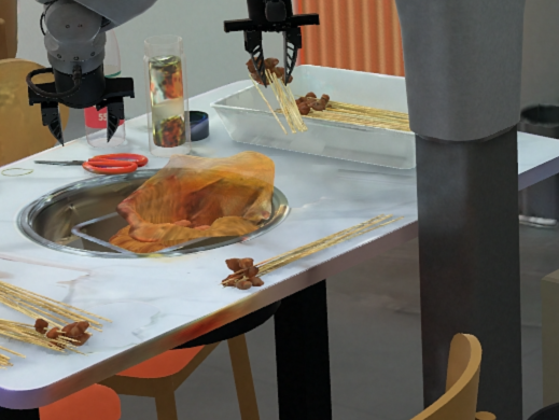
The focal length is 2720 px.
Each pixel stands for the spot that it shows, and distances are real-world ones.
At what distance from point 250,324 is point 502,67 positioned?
1.762 feet

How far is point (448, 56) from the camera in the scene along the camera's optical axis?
367.2 cm

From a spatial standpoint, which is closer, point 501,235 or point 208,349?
point 501,235

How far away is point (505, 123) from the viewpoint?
375.7cm

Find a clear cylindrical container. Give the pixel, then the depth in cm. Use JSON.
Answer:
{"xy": [162, 59], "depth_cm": 417.1}

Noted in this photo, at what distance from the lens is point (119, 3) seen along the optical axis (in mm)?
3443

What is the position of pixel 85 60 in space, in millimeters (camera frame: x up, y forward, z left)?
(196, 3568, 255)

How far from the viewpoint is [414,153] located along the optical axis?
4096 mm

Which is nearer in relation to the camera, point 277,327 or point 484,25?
point 484,25

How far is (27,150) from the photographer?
181.09 inches

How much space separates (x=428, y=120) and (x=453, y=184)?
99 mm

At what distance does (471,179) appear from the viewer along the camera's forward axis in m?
3.741

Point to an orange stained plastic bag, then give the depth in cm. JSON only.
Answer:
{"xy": [246, 192], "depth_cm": 398.5}

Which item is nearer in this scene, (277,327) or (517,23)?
(517,23)

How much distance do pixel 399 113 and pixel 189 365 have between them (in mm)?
545

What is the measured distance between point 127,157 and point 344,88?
404mm

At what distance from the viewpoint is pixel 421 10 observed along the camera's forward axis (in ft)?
12.021

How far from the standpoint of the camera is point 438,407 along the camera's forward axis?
304.6 centimetres

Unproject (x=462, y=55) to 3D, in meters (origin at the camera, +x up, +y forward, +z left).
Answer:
(0.209, 3.670, -0.247)
